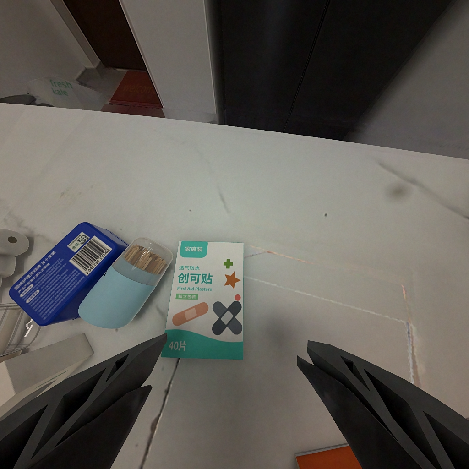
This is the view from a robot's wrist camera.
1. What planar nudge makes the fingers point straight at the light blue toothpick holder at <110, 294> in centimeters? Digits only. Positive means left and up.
(10.1, 1.3)
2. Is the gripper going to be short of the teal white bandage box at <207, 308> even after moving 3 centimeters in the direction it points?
Yes.
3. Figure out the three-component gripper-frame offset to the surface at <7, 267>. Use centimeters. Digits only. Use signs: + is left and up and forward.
(24.1, 2.5, 7.4)
